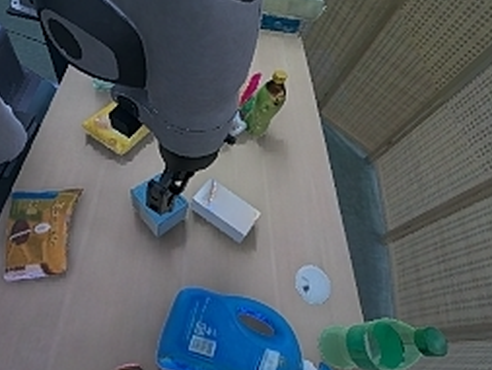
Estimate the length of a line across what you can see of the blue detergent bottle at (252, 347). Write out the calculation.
Physical span ≈ 21.3 cm
Opposite edges: (165, 322), (302, 362)
Span in the image = √((302 − 165)² + (362 − 322)²) = 143 px
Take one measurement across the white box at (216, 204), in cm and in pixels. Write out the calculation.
Physical span ≈ 12.5 cm
Opposite edges: (198, 191), (250, 228)
Span in the image = √((250 − 198)² + (228 − 191)²) = 64 px
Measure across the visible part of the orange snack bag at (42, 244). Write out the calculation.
Physical span ≈ 15.0 cm
Opposite edges: (41, 276), (45, 190)
Span in the image = √((45 − 41)² + (276 − 190)²) = 86 px
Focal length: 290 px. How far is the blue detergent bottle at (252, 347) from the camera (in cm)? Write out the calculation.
Distance from the camera = focal length × physical span / span in the image = 290 × 21.3 / 143 = 43.2 cm
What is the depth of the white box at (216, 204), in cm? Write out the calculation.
Distance from the camera = focal length × physical span / span in the image = 290 × 12.5 / 64 = 56.6 cm
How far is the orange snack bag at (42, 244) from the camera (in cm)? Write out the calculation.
Distance from the camera = focal length × physical span / span in the image = 290 × 15.0 / 86 = 50.6 cm
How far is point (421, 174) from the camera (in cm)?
142.6
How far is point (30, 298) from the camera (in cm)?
46.8
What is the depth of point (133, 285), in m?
0.512
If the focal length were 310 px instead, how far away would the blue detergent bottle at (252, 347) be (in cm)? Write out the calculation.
Distance from the camera = focal length × physical span / span in the image = 310 × 21.3 / 143 = 46.2 cm
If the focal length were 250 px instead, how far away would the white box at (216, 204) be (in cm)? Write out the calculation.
Distance from the camera = focal length × physical span / span in the image = 250 × 12.5 / 64 = 48.8 cm
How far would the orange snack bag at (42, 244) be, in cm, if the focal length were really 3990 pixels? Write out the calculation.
Distance from the camera = focal length × physical span / span in the image = 3990 × 15.0 / 86 = 695.9 cm
